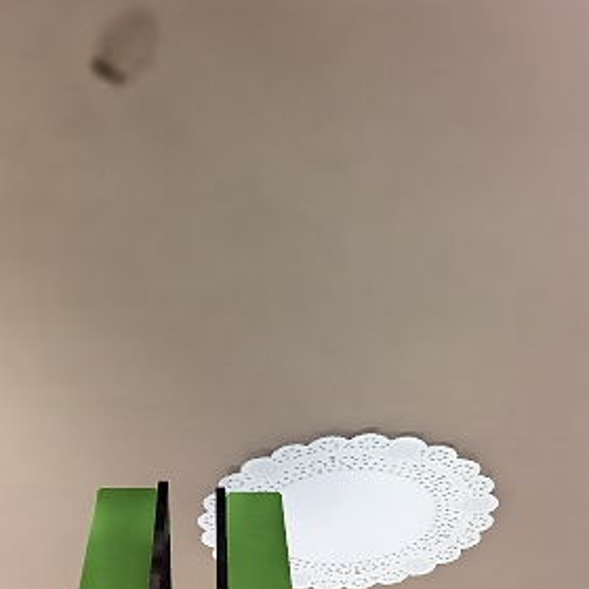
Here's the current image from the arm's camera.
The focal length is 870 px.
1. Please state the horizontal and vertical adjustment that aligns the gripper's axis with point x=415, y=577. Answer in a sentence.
To point right at point x=415, y=577, I need to shift 3.0 inches right and 5.9 inches down.
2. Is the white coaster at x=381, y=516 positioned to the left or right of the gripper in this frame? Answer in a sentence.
In this image, the white coaster sits on the gripper's right.
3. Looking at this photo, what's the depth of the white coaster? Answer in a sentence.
The white coaster lies at roughly 11.4 inches from the camera.
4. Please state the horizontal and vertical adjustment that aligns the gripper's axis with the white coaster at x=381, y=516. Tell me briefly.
Shift 2.3 inches right and 4.3 inches down.
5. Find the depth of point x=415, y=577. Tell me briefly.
The range from the camera to point x=415, y=577 is 12.7 inches.
